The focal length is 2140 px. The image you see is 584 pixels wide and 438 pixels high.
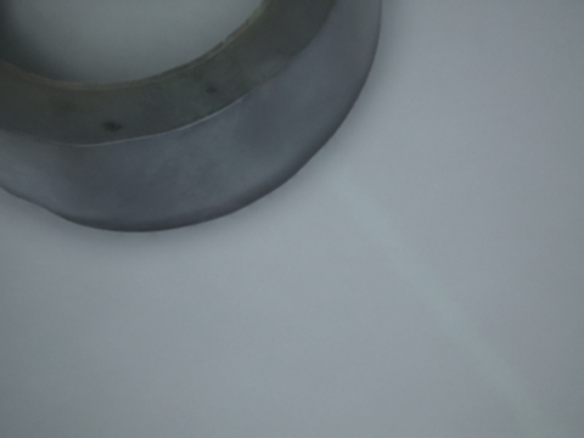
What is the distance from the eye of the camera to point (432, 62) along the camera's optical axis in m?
0.456

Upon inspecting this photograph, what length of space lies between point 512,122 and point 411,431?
0.229 feet

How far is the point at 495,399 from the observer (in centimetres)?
43.0

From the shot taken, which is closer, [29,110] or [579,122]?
[29,110]

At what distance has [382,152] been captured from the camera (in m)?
0.451

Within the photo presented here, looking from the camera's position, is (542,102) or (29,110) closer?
(29,110)

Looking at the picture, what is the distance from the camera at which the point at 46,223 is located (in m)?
0.453

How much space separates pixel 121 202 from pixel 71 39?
0.051 meters

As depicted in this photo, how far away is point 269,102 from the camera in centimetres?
41.3

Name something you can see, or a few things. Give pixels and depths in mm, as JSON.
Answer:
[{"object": "grey tape roll", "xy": [225, 111], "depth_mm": 404}]

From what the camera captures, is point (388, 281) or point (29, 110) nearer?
point (29, 110)

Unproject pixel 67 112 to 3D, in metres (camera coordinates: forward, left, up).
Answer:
(0.408, 0.043, 0.020)

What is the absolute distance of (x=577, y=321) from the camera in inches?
17.08

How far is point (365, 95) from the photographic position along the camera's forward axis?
0.455m

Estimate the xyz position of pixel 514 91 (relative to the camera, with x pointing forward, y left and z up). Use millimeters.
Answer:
(452, -47, 27)

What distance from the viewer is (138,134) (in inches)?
15.92

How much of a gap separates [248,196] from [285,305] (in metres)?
0.024

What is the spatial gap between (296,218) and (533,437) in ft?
0.223
